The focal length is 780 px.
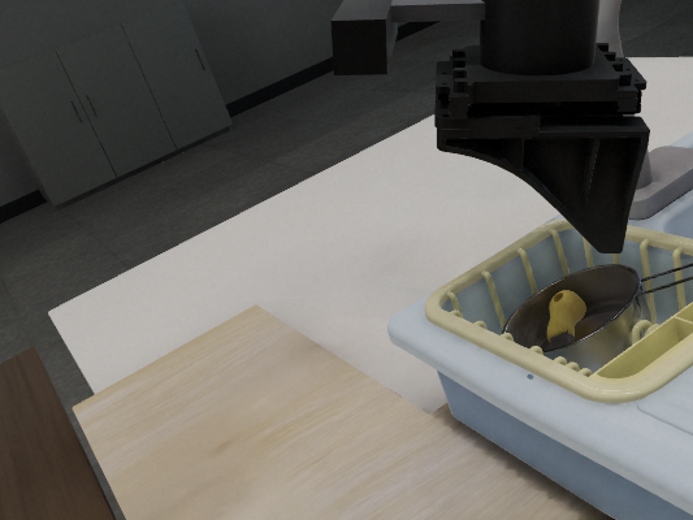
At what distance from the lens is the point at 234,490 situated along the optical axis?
0.58 metres

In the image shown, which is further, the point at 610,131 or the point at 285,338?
the point at 285,338

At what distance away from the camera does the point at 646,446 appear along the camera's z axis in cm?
35.9

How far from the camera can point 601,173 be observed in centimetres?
40.0

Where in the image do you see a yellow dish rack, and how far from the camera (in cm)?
(685, 328), 42.4 cm

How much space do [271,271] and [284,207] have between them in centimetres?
22.3

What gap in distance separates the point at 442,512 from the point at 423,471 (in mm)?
44

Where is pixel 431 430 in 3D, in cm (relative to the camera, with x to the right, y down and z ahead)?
(6.1, 12.3, 56.5)

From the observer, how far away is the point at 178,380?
30.09 inches

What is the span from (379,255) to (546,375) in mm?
487

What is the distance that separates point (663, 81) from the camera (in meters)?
1.10

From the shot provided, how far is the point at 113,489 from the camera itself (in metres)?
0.63

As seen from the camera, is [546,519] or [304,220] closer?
[546,519]

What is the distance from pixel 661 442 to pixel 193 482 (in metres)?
0.37

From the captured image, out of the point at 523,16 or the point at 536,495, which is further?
the point at 536,495

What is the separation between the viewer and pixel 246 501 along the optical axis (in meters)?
0.56

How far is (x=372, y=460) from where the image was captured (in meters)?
0.56

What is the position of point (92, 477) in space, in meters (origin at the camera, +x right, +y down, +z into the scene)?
(-0.231, 0.199, 0.717)
